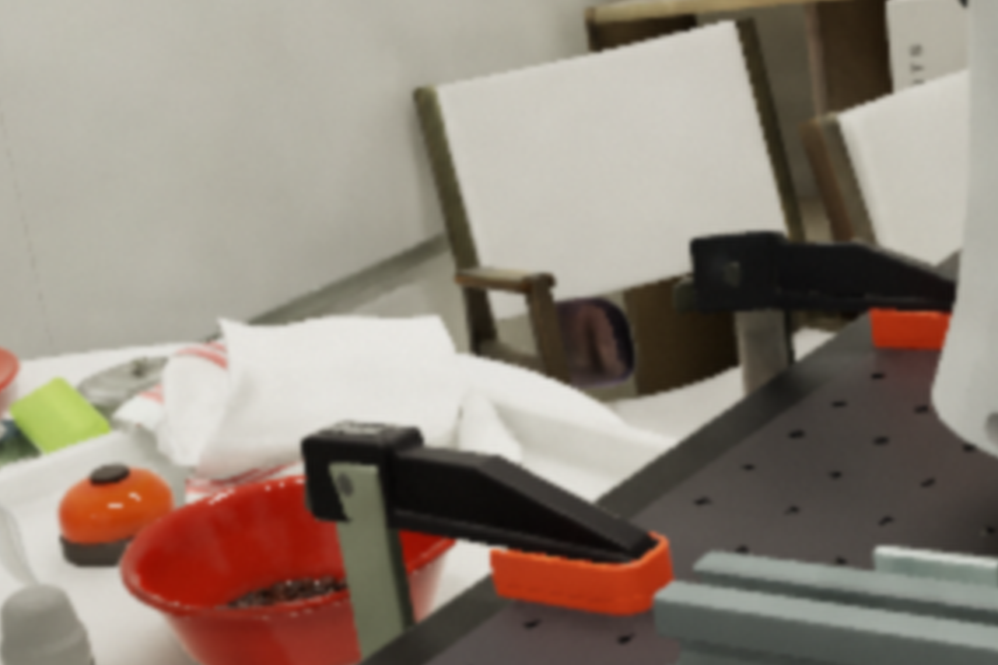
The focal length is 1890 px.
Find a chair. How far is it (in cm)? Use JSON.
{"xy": [523, 166], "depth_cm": 236.9}
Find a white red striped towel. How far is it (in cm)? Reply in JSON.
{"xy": [411, 372], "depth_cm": 113.4}
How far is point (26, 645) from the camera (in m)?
0.796
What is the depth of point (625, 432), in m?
1.019
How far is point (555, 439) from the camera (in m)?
1.067
